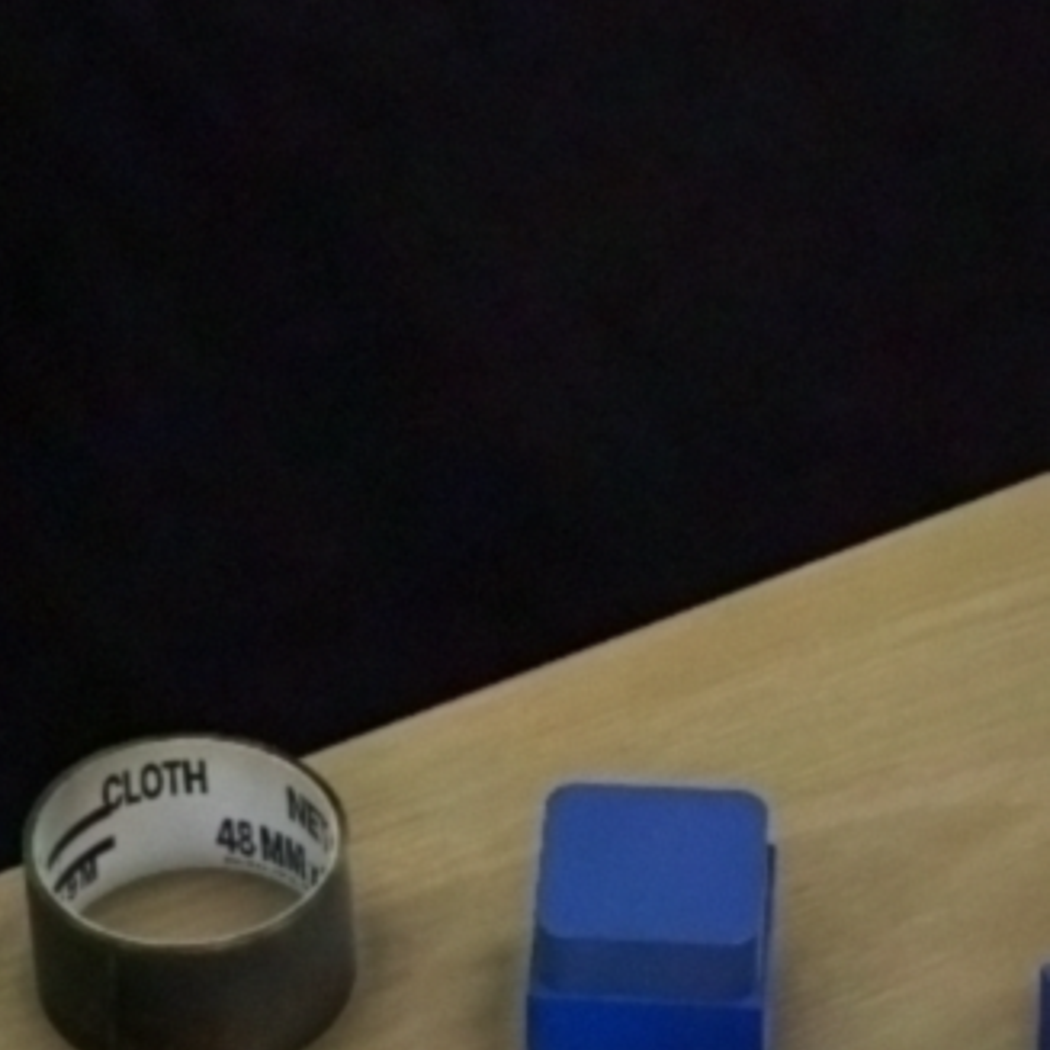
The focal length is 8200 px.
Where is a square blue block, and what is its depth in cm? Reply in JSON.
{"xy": [611, 1009], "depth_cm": 216.8}
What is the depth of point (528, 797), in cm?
228.1
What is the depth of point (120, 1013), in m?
2.191
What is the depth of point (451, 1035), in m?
2.212
